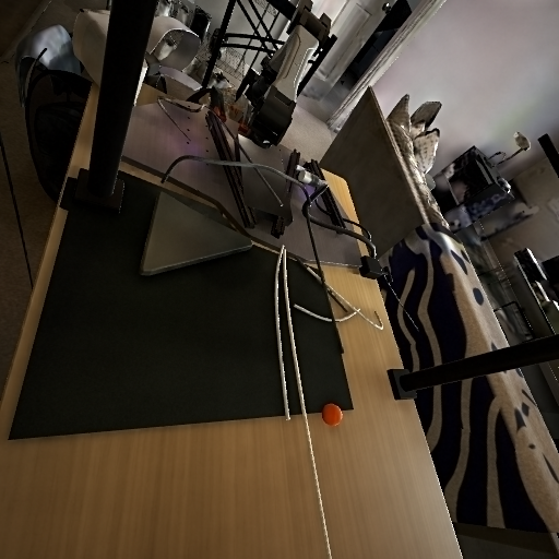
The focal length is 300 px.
whether the grey triangular slab near [186, 226] is farther from the viewer than the black chair near [206, 79] Nope.
Say the depth of point [471, 298]. (Unit: centimeters) Digits only. 108.3
Estimate how far from the lens point [78, 162] is. (Unit: centimeters) Digits only. 46.2
Find the distance between point [72, 365] and the camera. (Unit: centimeters) Digits only. 34.0
Which is the more faraway one, point [117, 304] or point [235, 219]? point [235, 219]
When you look at this picture and think about how far things are from the camera, which would you say is nearer, point [26, 516] or point [415, 414]? point [26, 516]
